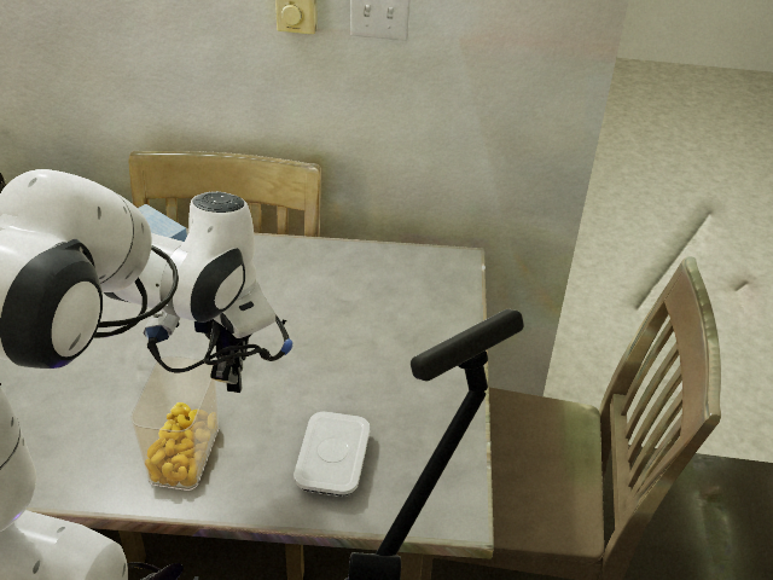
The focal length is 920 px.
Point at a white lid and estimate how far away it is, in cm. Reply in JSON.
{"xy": [336, 473], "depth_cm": 149.4}
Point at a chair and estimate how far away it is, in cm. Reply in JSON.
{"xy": [565, 527], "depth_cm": 182.8}
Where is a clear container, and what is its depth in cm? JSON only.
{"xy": [184, 452], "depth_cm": 142.8}
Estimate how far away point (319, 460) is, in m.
1.51
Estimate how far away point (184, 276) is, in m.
1.16
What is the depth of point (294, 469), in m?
1.54
